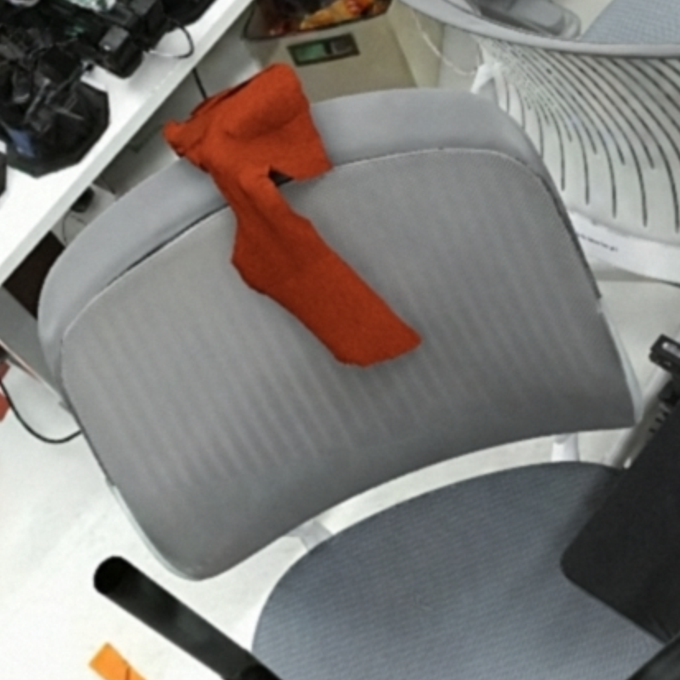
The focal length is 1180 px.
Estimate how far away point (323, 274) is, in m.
0.929
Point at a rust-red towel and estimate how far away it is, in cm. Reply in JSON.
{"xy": [265, 259], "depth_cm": 95.4}
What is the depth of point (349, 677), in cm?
117.0
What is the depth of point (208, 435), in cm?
106.3
